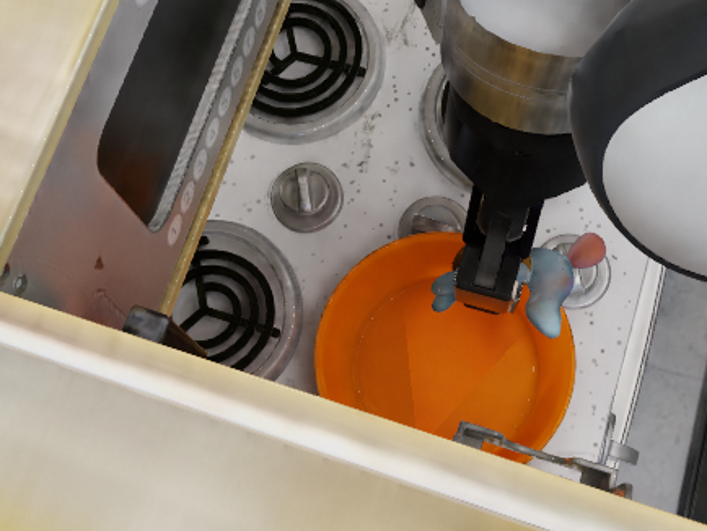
<question>For the log: distance between pixel (44,315) and the toy near (541,269), in inches? Roughly is fine. Tell me briefly.</question>
<answer>As the crow flies, pixel (44,315) to the toy near (541,269) is 15 in.</answer>
<question>For the log: distance between the hob knob near (307,191) and pixel (318,166), in inches? Roughly is fine. Tell me briefly.</question>
<answer>As the crow flies, the hob knob near (307,191) to pixel (318,166) is 1 in.</answer>
<question>For the log: distance between pixel (546,101) and pixel (62,497), in inches? Roughly is fine. Tell me briefly.</question>
<answer>As the crow flies, pixel (546,101) to pixel (62,497) is 10 in.</answer>
<question>For the log: distance between pixel (551,399) and pixel (191,10), in inches? Roughly is fine. Tell me briefly.</question>
<answer>As the crow flies, pixel (551,399) to pixel (191,10) is 14 in.</answer>
<question>Estimate depth: the toy near (541,269). Answer in inches. Roughly is fine. Tell me briefly.</question>
<answer>The range from the camera to the toy near (541,269) is 23 in.</answer>
<question>Say whether the hob knob near (307,191) is located less than 45 in from the camera that shot this.</question>
<answer>Yes</answer>
<question>What's the depth of pixel (2,513) in this frame, in inches? Roughly is fine. Tell me briefly.</question>
<answer>The distance between the lens and pixel (2,513) is 10 in.</answer>
